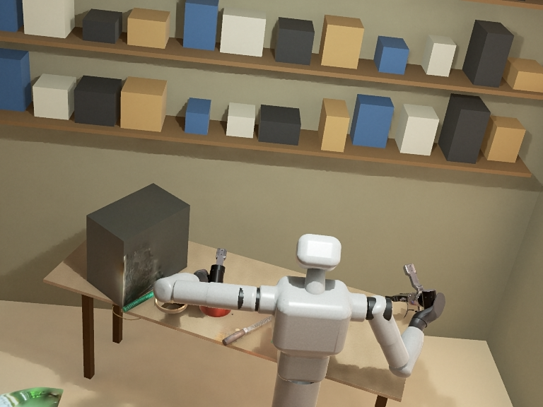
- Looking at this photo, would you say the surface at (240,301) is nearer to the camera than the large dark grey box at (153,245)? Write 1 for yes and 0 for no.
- 1
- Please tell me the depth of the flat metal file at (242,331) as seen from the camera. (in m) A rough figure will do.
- 2.9 m
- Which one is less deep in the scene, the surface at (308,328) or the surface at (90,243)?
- The surface at (308,328)
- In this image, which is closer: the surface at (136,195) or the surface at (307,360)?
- The surface at (307,360)
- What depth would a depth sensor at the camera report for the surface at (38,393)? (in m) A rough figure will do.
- 3.2 m
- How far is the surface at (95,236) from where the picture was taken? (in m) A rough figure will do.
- 2.9 m
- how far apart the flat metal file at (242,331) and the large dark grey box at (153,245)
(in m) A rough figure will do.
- 0.5 m
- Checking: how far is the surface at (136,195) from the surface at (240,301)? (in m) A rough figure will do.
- 1.0 m
